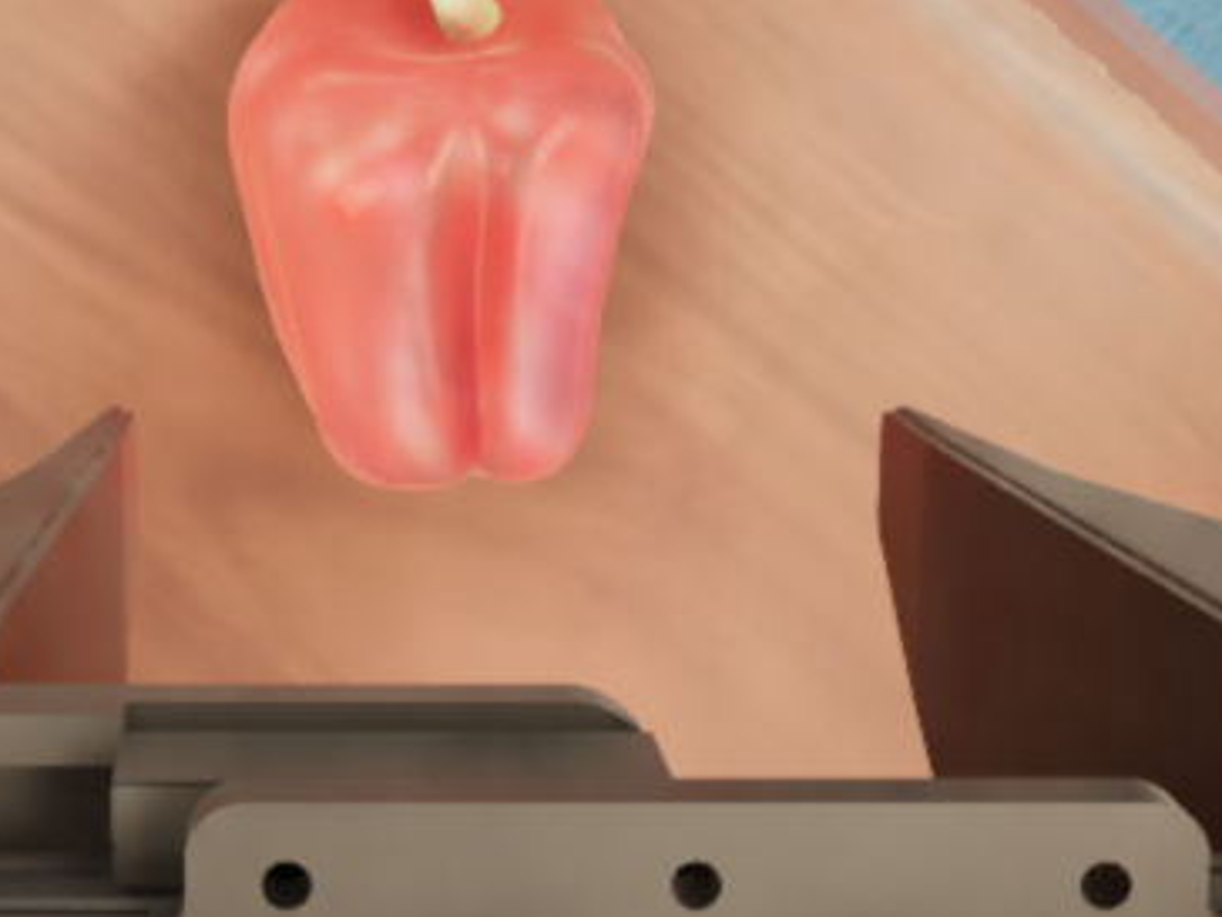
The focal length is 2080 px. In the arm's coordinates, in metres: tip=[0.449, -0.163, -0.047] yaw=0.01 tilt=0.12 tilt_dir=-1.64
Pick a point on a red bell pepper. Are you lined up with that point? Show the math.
Red bell pepper: at (458, 317)
Going straight down, the gripper lands at: (471, 323)
Gap right in the image: about -0.002 m
Gap up in the image: about 0.001 m
Image right, in the arm's axes = (cos(yaw), sin(yaw)) = (cos(0.01), sin(0.01)) = (1.000, 0.010)
Image up, in the arm's axes = (-sin(yaw), cos(yaw)) = (-0.010, 1.000)
Move = gap right * image right + gap up * image up = -0.002 * (1.000, 0.010) + 0.001 * (-0.010, 1.000) = (-0.002, 0.001) m
Goal = tip + move = (0.449, -0.163) + (-0.002, 0.001) = (0.447, -0.162) m
Distance to move = sqrt((-0.002)^2 + 0.001^2) = 0.002 m
Lined up (within 0.02 m)? 0.002 < 0.02, so yes
